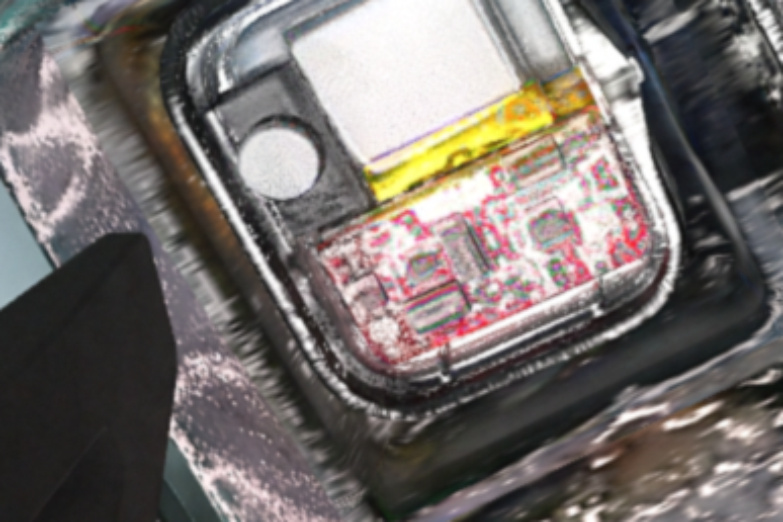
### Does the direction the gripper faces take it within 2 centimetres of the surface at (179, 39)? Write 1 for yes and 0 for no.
0

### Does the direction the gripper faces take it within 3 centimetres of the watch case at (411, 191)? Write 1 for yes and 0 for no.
1

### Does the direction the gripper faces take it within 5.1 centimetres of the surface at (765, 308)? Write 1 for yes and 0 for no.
1

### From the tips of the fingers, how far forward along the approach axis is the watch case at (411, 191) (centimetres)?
around 2.3 centimetres

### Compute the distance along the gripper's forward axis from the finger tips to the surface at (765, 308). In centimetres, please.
around 1.4 centimetres

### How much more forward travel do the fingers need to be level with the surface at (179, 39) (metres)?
around 0.025 metres

